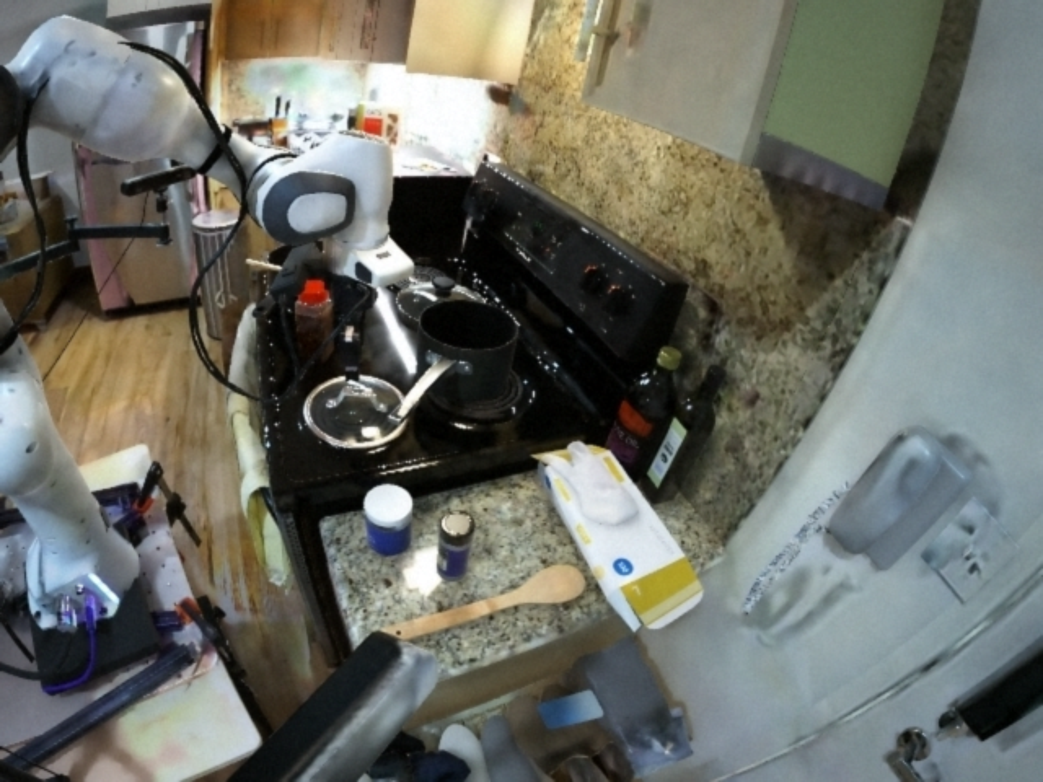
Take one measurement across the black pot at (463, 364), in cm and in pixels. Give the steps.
Actual size ≈ 16.5 cm
Edges: (415, 356), (506, 384)
Apparent size = √((506 − 415)² + (384 − 356)²) = 95 px
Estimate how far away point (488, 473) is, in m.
0.811
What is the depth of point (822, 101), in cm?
31.2
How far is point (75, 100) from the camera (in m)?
0.246
